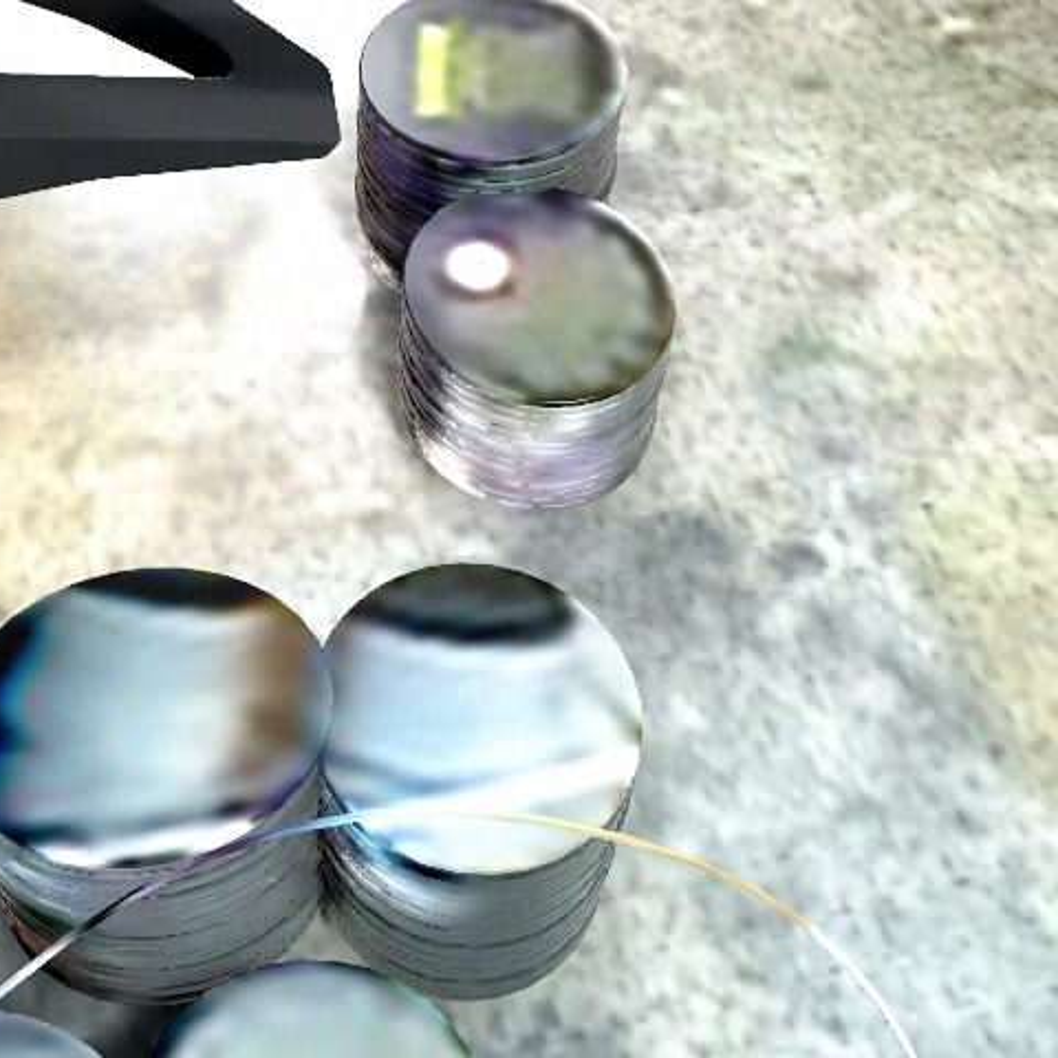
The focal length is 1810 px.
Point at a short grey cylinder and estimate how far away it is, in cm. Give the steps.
Position in the image: (585, 331)
Opposite edges: (406, 312), (674, 286)
Size in pixels = √((674 − 406)² + (312 − 286)²) = 269 px
True size ≈ 3.8 cm
Depth = focal length × true size ÷ size in pixels = 1810 × 3.8 ÷ 269 = 25.6 cm
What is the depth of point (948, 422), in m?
0.273
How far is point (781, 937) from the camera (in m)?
0.227
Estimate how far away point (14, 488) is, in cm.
26.7
